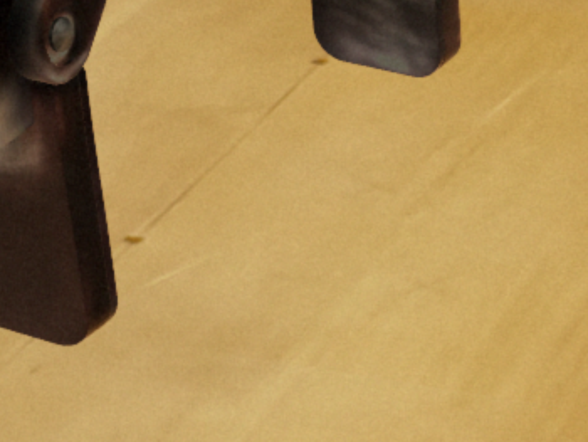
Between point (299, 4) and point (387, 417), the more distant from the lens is point (299, 4).
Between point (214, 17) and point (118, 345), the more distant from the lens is point (214, 17).
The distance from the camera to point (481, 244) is eighty-seven centimetres.
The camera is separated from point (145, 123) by ninety-six centimetres.
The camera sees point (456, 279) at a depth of eighty-five centimetres.
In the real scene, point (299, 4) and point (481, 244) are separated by nineteen centimetres, point to point.
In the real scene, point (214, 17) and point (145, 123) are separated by nine centimetres, point to point.
